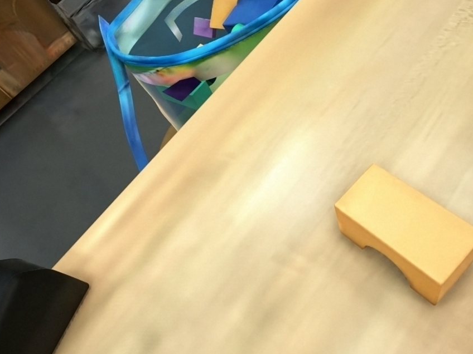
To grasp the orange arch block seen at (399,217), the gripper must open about 4.1 centimeters.
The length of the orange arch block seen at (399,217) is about 7.9 centimeters.
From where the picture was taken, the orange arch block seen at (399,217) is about 22.9 centimeters away.
